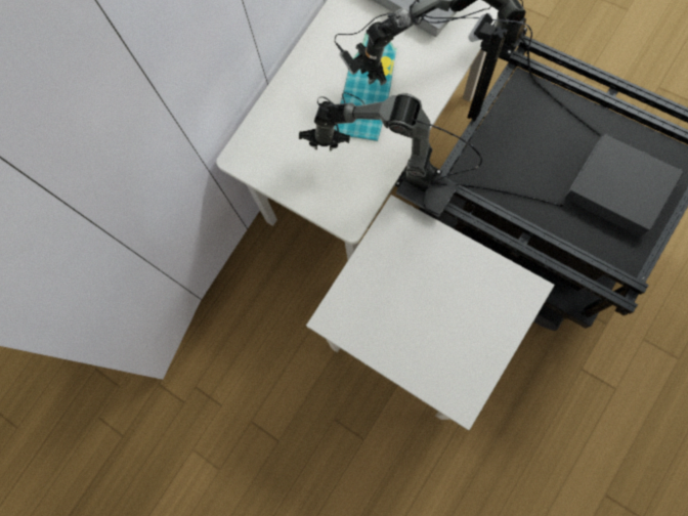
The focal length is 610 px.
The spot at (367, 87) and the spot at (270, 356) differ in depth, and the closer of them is the spot at (367, 87).
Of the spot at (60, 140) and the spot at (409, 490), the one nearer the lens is the spot at (60, 140).
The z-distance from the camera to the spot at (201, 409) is 9 ft.
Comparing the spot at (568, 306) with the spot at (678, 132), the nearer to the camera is the spot at (678, 132).
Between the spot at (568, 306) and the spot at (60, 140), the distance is 6 ft.
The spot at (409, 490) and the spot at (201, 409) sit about 3 ft from each other.
